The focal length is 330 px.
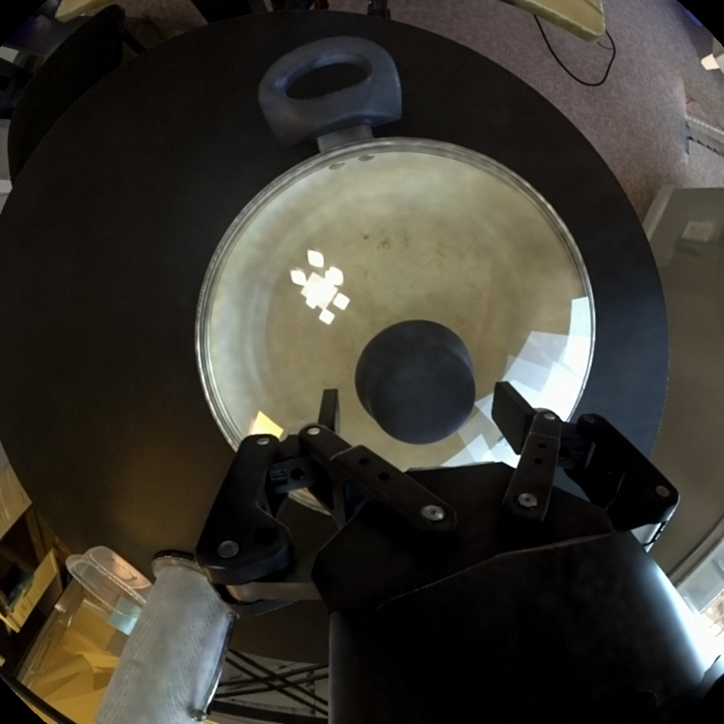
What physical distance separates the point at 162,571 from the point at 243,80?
1.983 feet

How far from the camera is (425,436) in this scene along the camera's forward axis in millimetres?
154

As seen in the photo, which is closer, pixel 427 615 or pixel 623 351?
pixel 427 615

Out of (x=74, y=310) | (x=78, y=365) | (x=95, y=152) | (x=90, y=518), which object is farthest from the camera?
(x=90, y=518)

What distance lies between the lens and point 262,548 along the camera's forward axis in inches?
2.60

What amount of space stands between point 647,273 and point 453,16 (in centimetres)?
115.0

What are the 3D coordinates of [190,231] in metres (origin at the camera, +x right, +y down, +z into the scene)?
(-0.141, -0.108, 0.234)

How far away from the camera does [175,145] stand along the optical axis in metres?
0.206

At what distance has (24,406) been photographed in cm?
29.0

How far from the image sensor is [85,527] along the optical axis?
37.0 centimetres

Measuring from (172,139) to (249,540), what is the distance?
30.0cm

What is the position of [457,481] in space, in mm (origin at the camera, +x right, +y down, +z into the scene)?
(28, 35, 90)

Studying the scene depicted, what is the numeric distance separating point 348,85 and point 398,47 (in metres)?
0.058

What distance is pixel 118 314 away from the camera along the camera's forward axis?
0.835 feet

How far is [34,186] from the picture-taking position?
19.7 centimetres

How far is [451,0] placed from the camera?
616mm

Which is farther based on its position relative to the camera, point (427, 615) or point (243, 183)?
point (243, 183)
